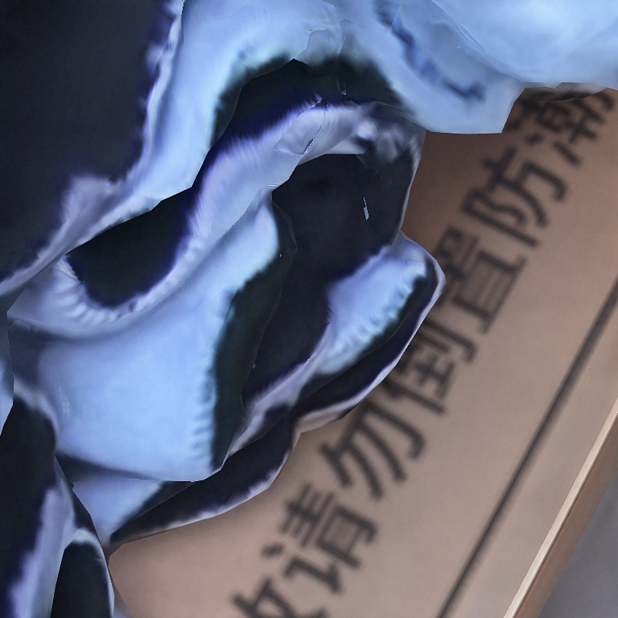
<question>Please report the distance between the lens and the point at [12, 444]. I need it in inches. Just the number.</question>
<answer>15.8</answer>
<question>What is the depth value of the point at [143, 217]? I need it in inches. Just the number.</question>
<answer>16.0</answer>
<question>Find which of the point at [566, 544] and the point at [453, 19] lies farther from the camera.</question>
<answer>point at [566, 544]</answer>
